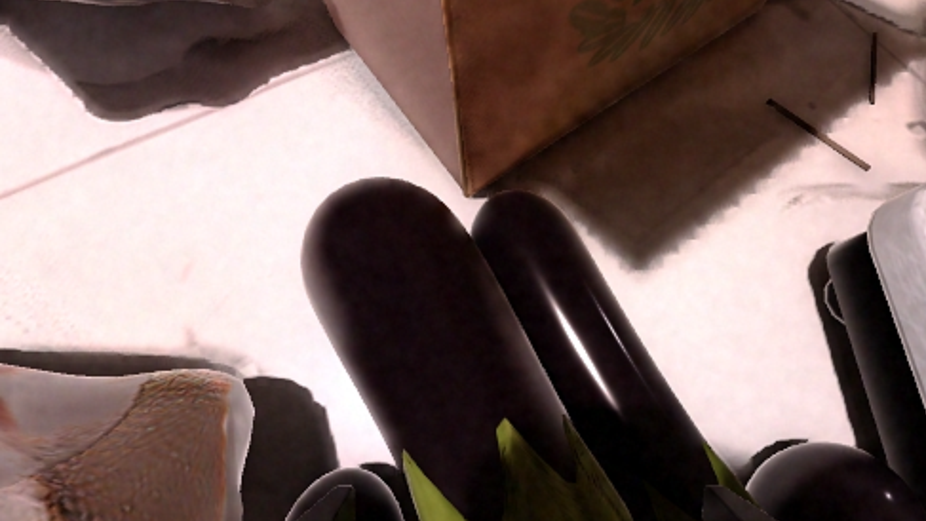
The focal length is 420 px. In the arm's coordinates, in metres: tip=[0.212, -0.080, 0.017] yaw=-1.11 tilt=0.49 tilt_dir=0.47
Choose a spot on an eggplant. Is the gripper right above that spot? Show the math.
Eggplant: pixel (531, 472)
Going straight down, the gripper lands at: (527, 501)
Offset right in the picture ≈ 0.002 m
Offset up in the picture ≈ 0.006 m
Picture right, in the arm's axes = (cos(yaw), sin(yaw)) = (cos(-1.11), sin(-1.11)) = (0.445, -0.896)
Picture up, in the arm's axes = (-sin(yaw), cos(yaw)) = (0.896, 0.445)
Move = offset right × picture right + offset up × picture up = 0.002 × (0.445, -0.896) + 0.006 × (0.896, 0.445) = (0.006, 0.001) m
New position = tip + move = (0.212, -0.080) + (0.006, 0.001) = (0.218, -0.079) m
Distance to move = √(0.006² + 0.001²) = 0.006 m
Lined up (within 0.02 m)? 0.006 < 0.02, so yes
